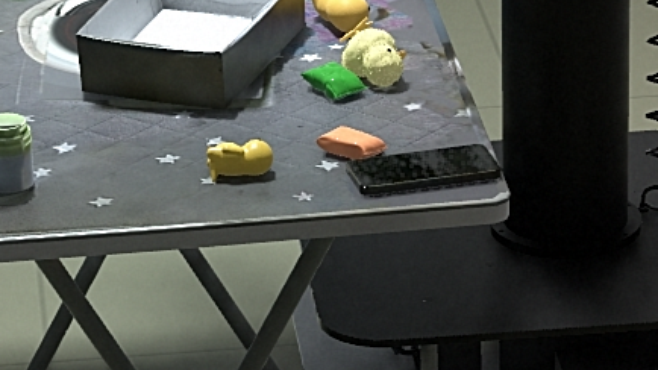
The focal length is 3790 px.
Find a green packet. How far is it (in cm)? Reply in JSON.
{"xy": [331, 76], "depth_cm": 429.8}
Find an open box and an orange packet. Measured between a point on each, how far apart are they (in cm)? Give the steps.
Open box: pixel (164, 29), depth ≈ 450.6 cm
Orange packet: pixel (338, 143), depth ≈ 413.9 cm
Gap across the image ≈ 23.6 cm
Depth gap = 450.6 − 413.9 = 36.7 cm
Total distance = √(gap across the image² + depth gap²) = √(23.6² + 36.7²) = 43.6 cm
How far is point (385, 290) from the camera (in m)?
4.622
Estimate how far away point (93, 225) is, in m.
4.015
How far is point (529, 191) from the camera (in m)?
4.683
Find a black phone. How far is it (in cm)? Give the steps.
Position in the image: (482, 164)
Edge pixels: (350, 178), (495, 160)
Apparent span = √((495 − 350)² + (178 − 160)²) = 146 px
True span ≈ 16.0 cm
Distance from the camera = focal length × true span / apparent span = 3790 × 16.0 / 146 = 415.3 cm
